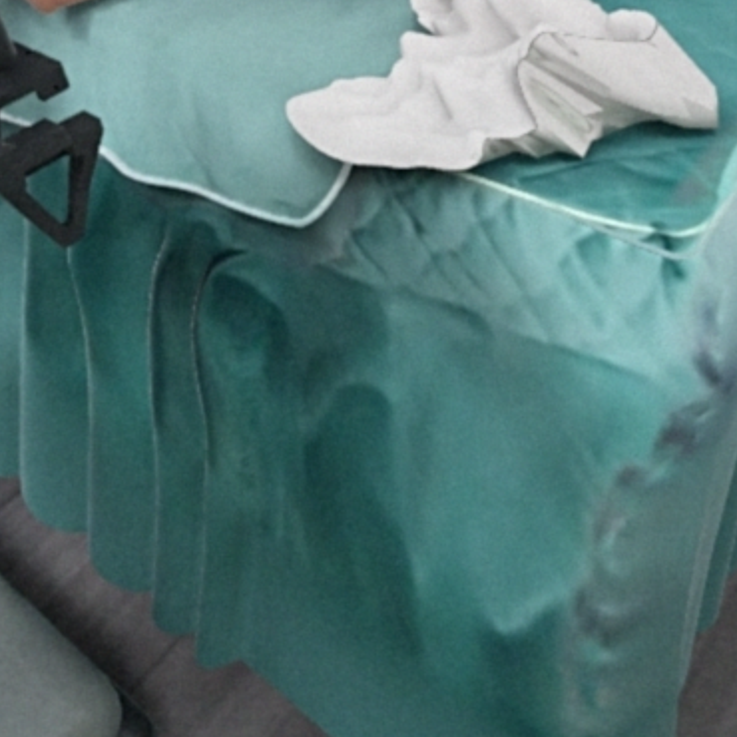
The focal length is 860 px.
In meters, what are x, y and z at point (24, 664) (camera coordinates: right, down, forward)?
(-0.300, 0.253, 0.802)

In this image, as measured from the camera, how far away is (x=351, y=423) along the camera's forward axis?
600 millimetres

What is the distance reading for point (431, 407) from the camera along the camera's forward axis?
549 millimetres

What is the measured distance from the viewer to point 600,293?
0.439 m

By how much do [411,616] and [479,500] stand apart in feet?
0.426

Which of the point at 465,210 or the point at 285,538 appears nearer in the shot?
the point at 465,210

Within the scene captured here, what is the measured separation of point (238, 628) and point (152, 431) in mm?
189

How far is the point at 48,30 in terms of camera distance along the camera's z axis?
66.6cm

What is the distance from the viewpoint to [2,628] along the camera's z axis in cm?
82.7

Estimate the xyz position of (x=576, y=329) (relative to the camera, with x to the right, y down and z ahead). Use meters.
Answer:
(0.110, -0.022, 0.453)

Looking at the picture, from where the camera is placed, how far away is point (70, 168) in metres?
0.470

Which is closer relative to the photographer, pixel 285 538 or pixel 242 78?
pixel 242 78

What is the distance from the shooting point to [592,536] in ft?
1.641

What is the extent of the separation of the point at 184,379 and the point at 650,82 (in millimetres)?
410

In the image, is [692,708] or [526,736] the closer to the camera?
[526,736]

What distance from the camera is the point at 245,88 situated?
0.558 m

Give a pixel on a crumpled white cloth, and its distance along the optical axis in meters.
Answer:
(496, 60), 0.482 meters

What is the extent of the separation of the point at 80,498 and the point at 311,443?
35.6 cm
